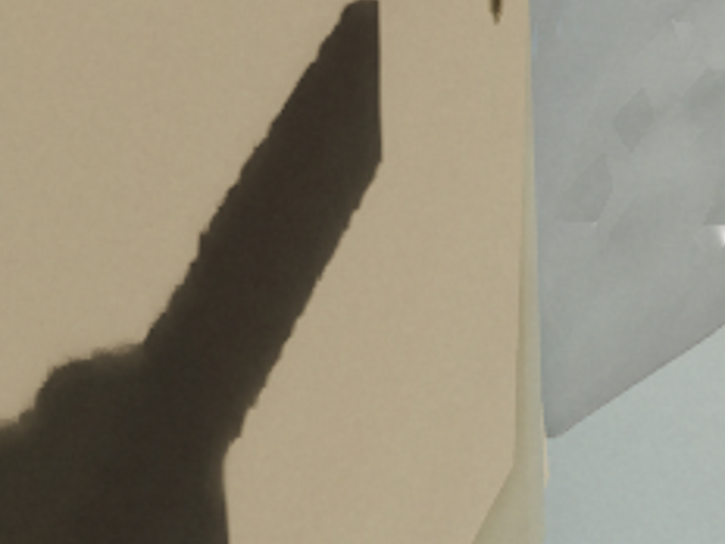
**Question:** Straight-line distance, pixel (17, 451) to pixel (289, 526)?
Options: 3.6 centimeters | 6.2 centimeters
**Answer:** 6.2 centimeters

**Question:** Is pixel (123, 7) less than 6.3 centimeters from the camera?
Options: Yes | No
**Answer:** No

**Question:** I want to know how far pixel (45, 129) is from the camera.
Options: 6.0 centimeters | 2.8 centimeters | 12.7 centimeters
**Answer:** 12.7 centimeters

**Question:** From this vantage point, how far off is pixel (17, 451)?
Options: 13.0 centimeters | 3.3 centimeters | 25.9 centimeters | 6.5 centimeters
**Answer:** 13.0 centimeters

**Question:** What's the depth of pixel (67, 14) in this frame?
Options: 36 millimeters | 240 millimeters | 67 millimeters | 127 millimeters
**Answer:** 127 millimeters

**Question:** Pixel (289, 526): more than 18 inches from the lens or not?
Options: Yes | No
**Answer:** No

